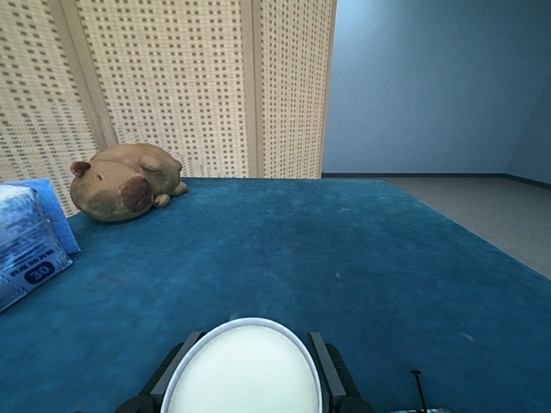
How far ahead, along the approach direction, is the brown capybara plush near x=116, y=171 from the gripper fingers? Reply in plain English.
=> For the fingertips to be even with the brown capybara plush near x=116, y=171, the arm must advance 21.8 cm.
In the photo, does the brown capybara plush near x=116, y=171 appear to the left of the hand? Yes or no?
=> yes
